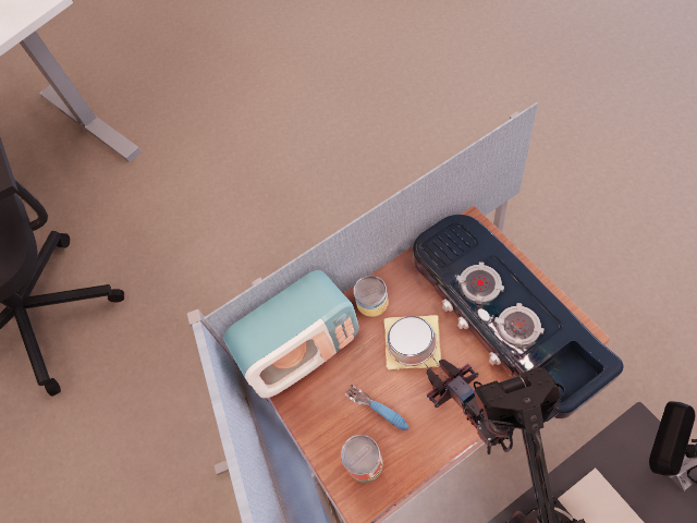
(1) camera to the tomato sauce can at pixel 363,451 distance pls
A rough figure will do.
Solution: ~1.0 meters.
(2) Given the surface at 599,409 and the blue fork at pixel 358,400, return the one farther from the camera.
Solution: The surface at 599,409.
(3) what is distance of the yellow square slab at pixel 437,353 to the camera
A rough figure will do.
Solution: ~1.2 meters.
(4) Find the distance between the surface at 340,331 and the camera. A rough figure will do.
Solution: ~1.1 meters.
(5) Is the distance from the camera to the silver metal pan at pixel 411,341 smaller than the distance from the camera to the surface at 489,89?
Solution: Yes.
